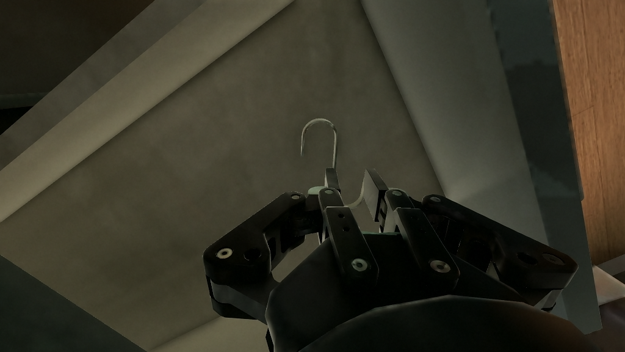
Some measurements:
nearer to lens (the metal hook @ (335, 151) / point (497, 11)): point (497, 11)
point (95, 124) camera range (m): 0.159
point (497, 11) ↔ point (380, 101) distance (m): 0.130
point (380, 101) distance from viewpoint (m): 0.210
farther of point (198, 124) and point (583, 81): point (583, 81)
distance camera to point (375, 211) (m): 0.142
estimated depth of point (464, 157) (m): 0.159
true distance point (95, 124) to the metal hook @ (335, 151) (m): 0.165
